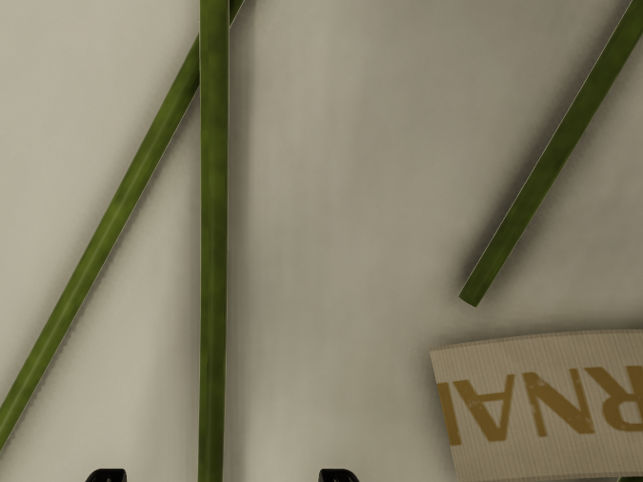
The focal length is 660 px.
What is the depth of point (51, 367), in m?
0.144
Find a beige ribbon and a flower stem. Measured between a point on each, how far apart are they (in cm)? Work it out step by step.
Beige ribbon: pixel (554, 412), depth ≈ 11.1 cm
Flower stem: pixel (217, 230), depth ≈ 12.3 cm
Difference in the image plane ≈ 6.5 cm
Depth difference = 12.3 - 11.1 = 1.2 cm
Straight-line distance = √(difference in the image plane² + depth difference²) = √(6.5² + 1.2²) = 6.6 cm
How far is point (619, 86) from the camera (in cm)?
13.2
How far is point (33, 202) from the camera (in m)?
0.149
